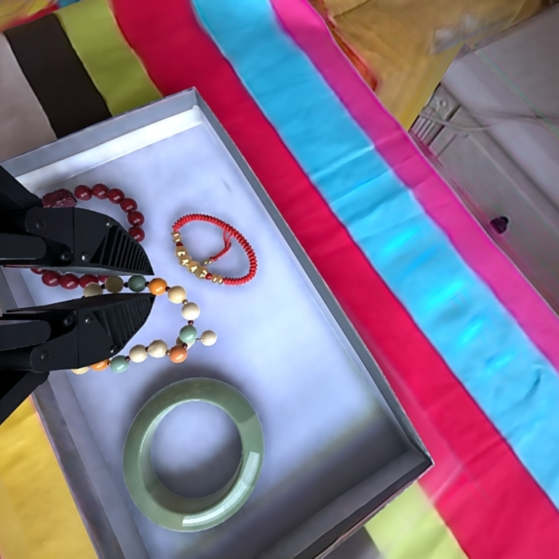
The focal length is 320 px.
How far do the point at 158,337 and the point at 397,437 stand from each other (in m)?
0.18

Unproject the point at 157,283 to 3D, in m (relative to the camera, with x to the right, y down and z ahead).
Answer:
(-0.065, 0.002, 0.168)

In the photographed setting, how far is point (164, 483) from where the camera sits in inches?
7.69

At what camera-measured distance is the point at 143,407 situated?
193mm

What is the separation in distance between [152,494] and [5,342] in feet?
0.45

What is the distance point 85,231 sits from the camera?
12.2 centimetres

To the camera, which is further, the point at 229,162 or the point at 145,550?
the point at 229,162

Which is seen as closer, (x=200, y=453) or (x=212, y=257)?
(x=200, y=453)

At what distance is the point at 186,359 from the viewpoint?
216mm

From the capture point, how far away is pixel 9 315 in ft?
0.35

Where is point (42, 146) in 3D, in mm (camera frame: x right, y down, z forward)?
(-162, -91, 215)

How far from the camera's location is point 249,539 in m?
0.19

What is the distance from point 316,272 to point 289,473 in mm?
130

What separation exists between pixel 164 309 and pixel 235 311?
0.05 m

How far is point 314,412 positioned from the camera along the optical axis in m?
0.21

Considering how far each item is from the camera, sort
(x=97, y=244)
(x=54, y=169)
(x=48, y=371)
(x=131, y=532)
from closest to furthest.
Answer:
(x=48, y=371) → (x=97, y=244) → (x=131, y=532) → (x=54, y=169)

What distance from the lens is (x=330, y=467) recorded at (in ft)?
0.67
